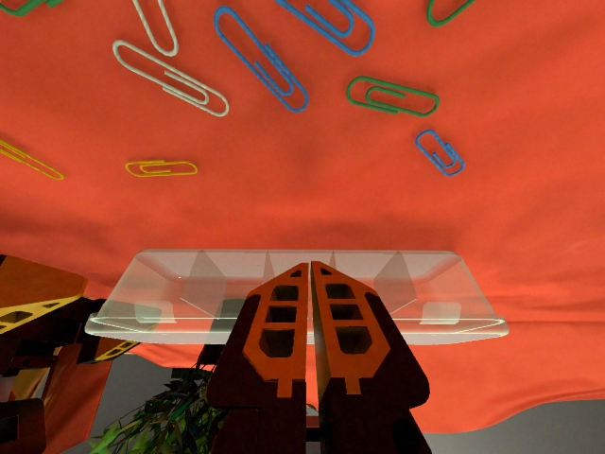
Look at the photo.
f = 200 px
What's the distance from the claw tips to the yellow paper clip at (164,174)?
9.0 cm
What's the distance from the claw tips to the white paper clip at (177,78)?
9.9 cm
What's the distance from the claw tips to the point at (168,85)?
9.9 cm
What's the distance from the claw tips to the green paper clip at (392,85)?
8.9 cm
